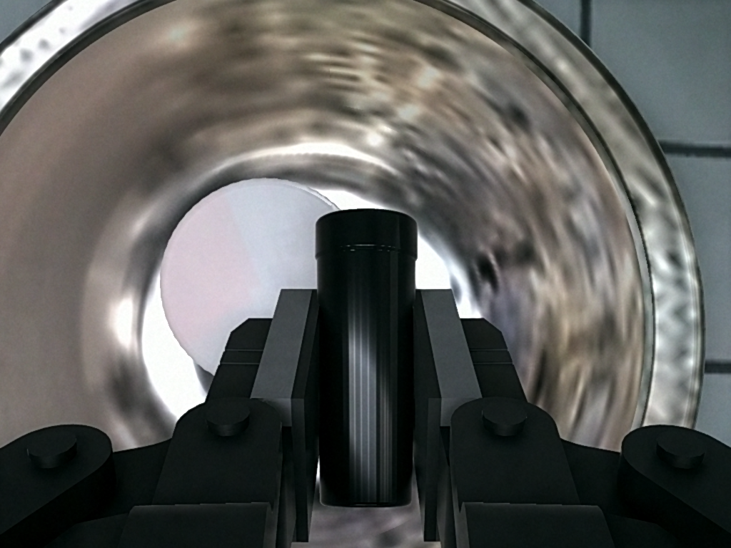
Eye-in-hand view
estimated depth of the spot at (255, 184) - 0.163 m
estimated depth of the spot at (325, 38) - 0.158 m
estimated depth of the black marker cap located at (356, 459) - 0.119 m
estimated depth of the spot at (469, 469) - 0.087 m
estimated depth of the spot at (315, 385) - 0.120 m
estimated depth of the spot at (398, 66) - 0.161 m
